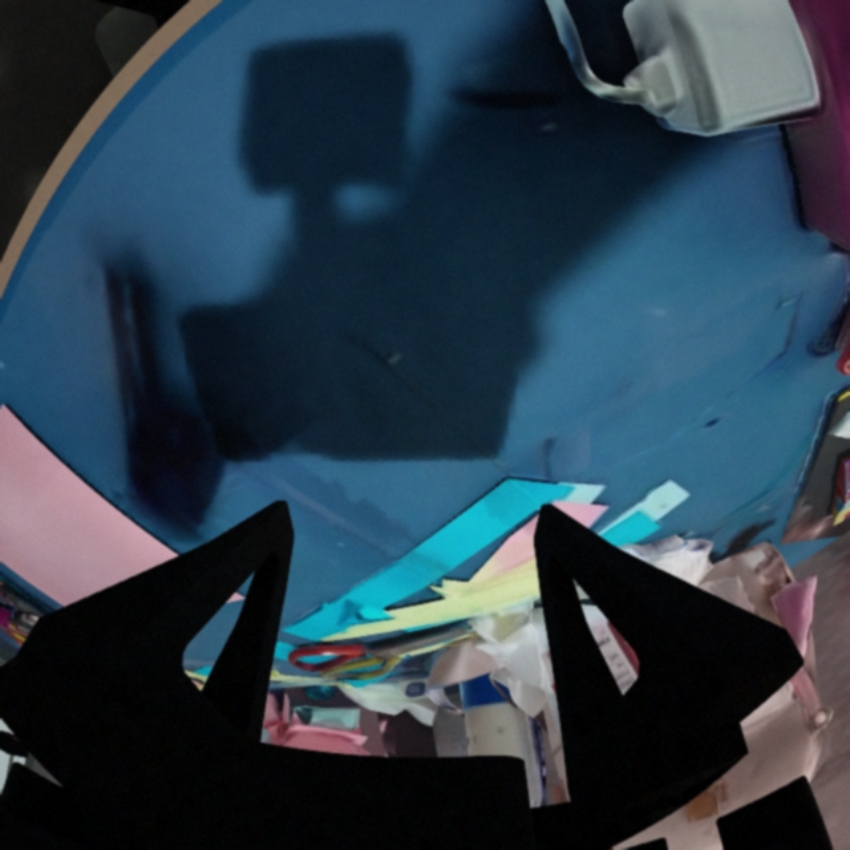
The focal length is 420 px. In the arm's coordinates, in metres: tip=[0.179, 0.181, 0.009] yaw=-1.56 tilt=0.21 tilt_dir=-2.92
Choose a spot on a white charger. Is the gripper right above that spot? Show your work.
White charger: at (709, 81)
Where the gripper would land: (409, 393)
Error right in the picture ≈ 0.077 m
Error up in the picture ≈ 0.122 m
Picture right, in the arm's axes = (cos(yaw), sin(yaw)) = (cos(-1.56), sin(-1.56)) = (0.011, -1.000)
Picture up, in the arm's axes = (-sin(yaw), cos(yaw)) = (1.000, 0.011)
Move = error right × picture right + error up × picture up = 0.077 × (0.011, -1.000) + 0.122 × (1.000, 0.011) = (0.123, -0.076) m
New position = tip + move = (0.179, 0.181) + (0.123, -0.076) = (0.302, 0.105) m
Distance to move = √(0.123² + (-0.076)²) = 0.145 m
Lined up (within 0.02 m)? 0.145 ≥ 0.02, so no
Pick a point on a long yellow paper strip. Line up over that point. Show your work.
Long yellow paper strip: at (510, 587)
Where the gripper would land: (409, 393)
Error right in the picture ≈ 0.066 m
Error up in the picture ≈ -0.158 m
Picture right, in the arm's axes = (cos(yaw), sin(yaw)) = (cos(-1.56), sin(-1.56)) = (0.011, -1.000)
Picture up, in the arm's axes = (-sin(yaw), cos(yaw)) = (1.000, 0.011)
Move = error right × picture right + error up × picture up = 0.066 × (0.011, -1.000) + (-0.158) × (1.000, 0.011) = (-0.157, -0.068) m
New position = tip + move = (0.179, 0.181) + (-0.157, -0.068) = (0.022, 0.113) m
Distance to move = √((-0.157)² + (-0.068)²) = 0.171 m
Lined up already (within 0.02 m)? 0.171 ≥ 0.02, so no
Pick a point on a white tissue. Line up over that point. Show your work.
White tissue: at (519, 648)
Where the gripper would land: (409, 393)
Error right in the picture ≈ 0.078 m
Error up in the picture ≈ -0.205 m
Picture right, in the arm's axes = (cos(yaw), sin(yaw)) = (cos(-1.56), sin(-1.56)) = (0.011, -1.000)
Picture up, in the arm's axes = (-sin(yaw), cos(yaw)) = (1.000, 0.011)
Move = error right × picture right + error up × picture up = 0.078 × (0.011, -1.000) + (-0.205) × (1.000, 0.011) = (-0.204, -0.080) m
New position = tip + move = (0.179, 0.181) + (-0.204, -0.080) = (-0.025, 0.101) m
Distance to move = √((-0.204)² + (-0.080)²) = 0.219 m
Lined up already (within 0.02 m)? 0.219 ≥ 0.02, so no
